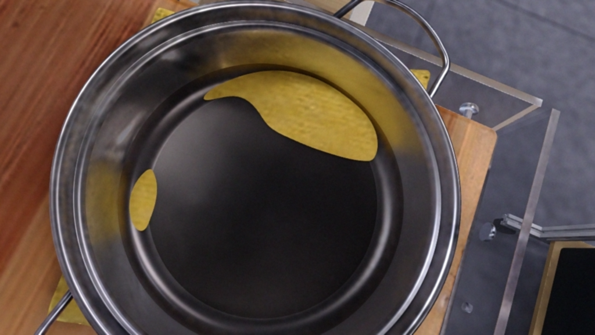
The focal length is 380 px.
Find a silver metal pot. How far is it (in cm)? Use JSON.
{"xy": [380, 242], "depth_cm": 12.1}
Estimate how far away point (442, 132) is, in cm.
9.9
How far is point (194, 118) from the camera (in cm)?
12.4
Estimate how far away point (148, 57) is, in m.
0.10
